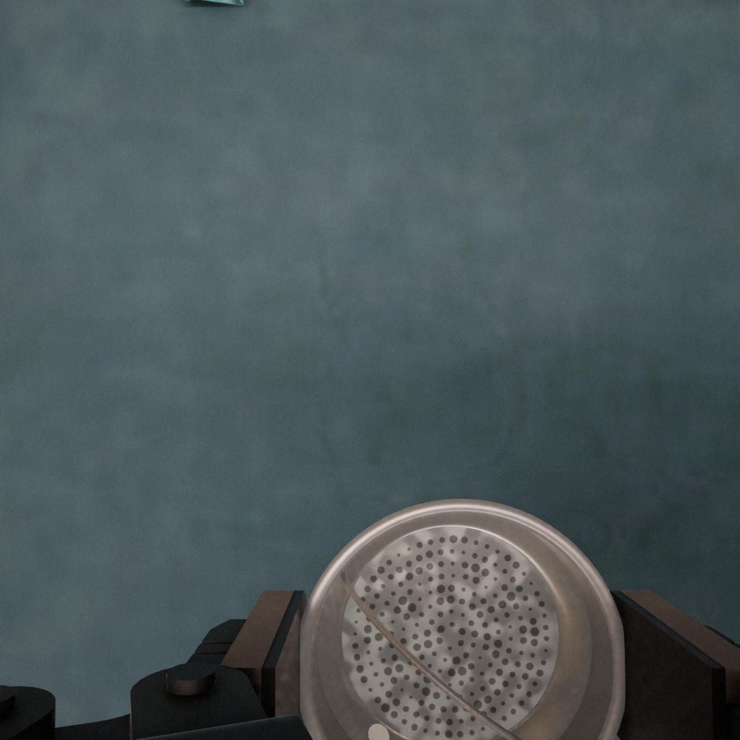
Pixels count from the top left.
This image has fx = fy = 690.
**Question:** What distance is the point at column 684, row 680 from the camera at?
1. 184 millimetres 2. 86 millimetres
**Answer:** 2

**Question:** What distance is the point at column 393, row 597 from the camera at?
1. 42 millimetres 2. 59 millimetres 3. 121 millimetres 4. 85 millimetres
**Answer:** 3

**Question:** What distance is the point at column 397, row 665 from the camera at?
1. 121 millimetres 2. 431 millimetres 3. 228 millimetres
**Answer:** 1

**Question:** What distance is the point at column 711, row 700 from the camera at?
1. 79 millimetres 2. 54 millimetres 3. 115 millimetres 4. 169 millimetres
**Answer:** 1

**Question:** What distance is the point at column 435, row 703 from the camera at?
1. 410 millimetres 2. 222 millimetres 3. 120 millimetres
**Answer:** 3

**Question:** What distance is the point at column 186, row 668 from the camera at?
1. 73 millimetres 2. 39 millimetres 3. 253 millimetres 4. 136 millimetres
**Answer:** 1

